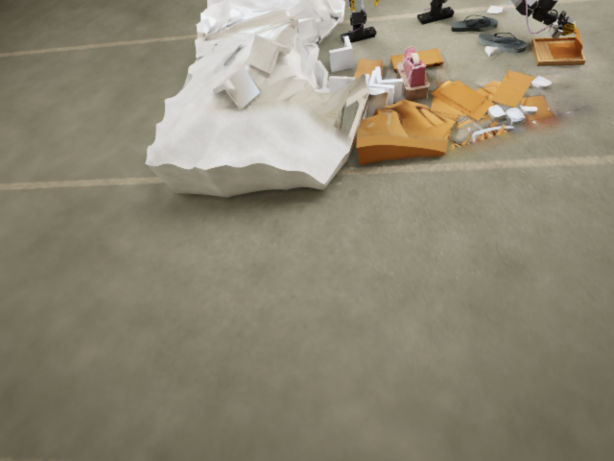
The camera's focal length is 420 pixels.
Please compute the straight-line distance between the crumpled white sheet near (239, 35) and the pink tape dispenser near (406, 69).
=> 83 centimeters.
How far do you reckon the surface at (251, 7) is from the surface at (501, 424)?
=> 223 centimeters.
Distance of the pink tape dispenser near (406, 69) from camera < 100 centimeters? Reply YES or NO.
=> NO.
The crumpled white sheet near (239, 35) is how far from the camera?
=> 207 centimeters.
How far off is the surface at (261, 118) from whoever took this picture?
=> 174 centimeters.
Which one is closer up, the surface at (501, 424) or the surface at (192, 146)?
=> The surface at (501, 424).
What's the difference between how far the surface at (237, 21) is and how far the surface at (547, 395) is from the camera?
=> 94 centimeters.
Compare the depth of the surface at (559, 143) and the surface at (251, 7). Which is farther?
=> The surface at (251, 7).
